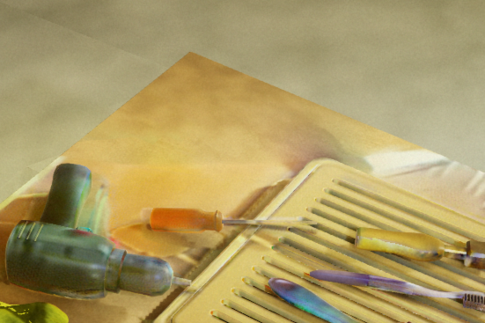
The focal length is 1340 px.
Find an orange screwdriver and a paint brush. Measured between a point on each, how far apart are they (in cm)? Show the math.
Orange screwdriver: at (170, 219), depth ≈ 142.1 cm
Paint brush: at (306, 299), depth ≈ 130.9 cm
Gap across the image ≈ 15.5 cm
Depth gap = 142.1 − 130.9 = 11.2 cm
Distance = √(gap across the image² + depth gap²) = √(15.5² + 11.2²) = 19.1 cm
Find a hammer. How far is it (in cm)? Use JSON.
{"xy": [410, 243], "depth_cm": 138.3}
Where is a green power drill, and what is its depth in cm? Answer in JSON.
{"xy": [84, 260], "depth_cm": 129.9}
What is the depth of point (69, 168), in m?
1.440
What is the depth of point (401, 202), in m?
1.473
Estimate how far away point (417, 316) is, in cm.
132.4
